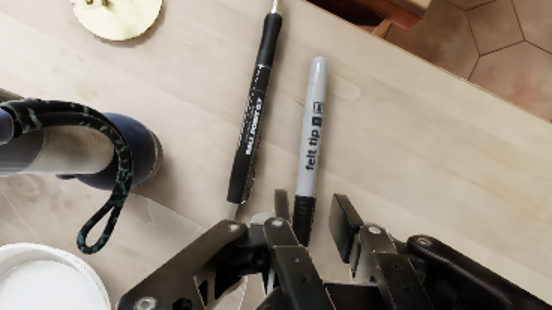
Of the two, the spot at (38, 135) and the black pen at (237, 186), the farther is the black pen at (237, 186).
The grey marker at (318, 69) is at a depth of 0.180 m.
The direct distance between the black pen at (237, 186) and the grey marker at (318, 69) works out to 0.086 m.
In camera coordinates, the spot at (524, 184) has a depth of 0.201 m.
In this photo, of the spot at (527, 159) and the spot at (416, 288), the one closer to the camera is the spot at (416, 288).
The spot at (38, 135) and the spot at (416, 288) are 0.122 m apart.
